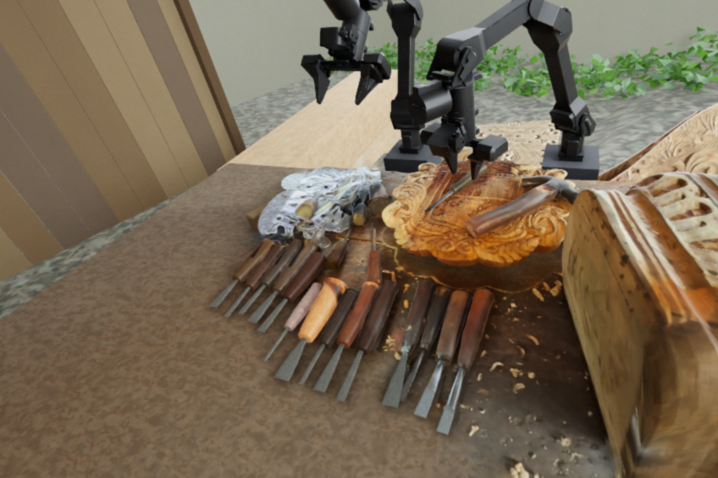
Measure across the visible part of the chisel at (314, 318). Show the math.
True size ≈ 19.3 cm
Edge pixels: (278, 378), (338, 279)
Size in the image = √((338 − 278)² + (378 − 279)²) = 116 px
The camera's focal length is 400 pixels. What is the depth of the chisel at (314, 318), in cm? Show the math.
Distance from the camera = focal length × true size / size in the image = 400 × 19.3 / 116 = 66.6 cm
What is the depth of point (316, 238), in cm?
88.8
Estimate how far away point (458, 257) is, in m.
0.703
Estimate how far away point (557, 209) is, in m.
0.782
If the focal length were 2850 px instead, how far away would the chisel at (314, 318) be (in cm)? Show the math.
Distance from the camera = focal length × true size / size in the image = 2850 × 19.3 / 116 = 474.2 cm
